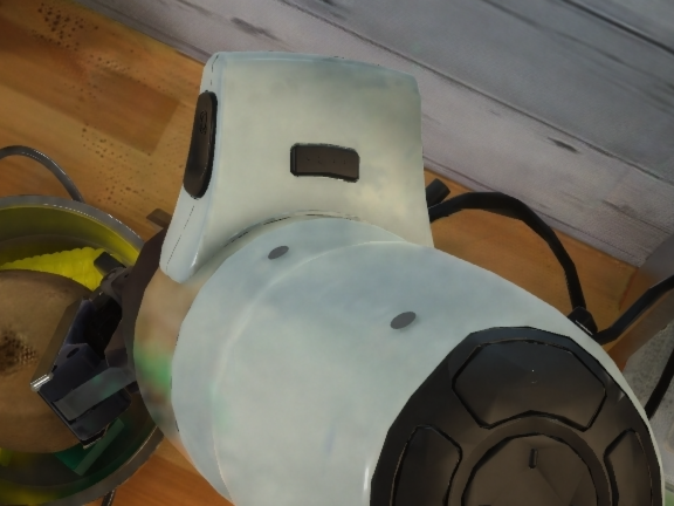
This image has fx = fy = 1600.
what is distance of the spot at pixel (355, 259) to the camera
386mm
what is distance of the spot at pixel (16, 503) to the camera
699mm
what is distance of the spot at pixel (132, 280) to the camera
523mm
